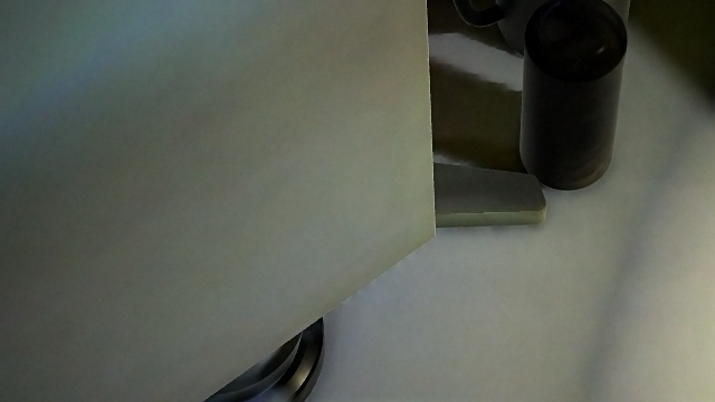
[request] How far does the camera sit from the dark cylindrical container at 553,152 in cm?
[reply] 159
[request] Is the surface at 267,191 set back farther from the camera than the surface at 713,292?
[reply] No
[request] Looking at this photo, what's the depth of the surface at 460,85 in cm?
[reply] 170
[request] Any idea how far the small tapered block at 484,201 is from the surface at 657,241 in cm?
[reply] 15
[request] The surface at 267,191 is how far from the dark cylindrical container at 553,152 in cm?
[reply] 65
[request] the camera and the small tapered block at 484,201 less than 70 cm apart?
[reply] No
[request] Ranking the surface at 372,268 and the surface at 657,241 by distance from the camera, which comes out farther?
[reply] surface at 657,241
